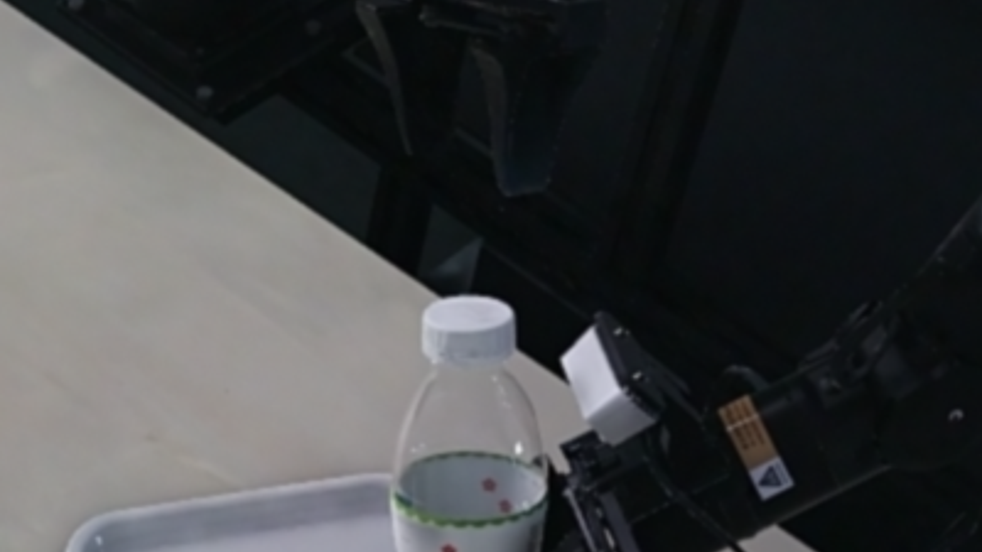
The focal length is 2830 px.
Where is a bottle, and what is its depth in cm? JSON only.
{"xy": [462, 501], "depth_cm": 123.2}
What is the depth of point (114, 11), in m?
1.66
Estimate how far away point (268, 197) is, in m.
1.61
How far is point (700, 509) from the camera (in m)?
1.26
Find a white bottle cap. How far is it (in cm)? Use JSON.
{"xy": [460, 322], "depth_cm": 122.4}
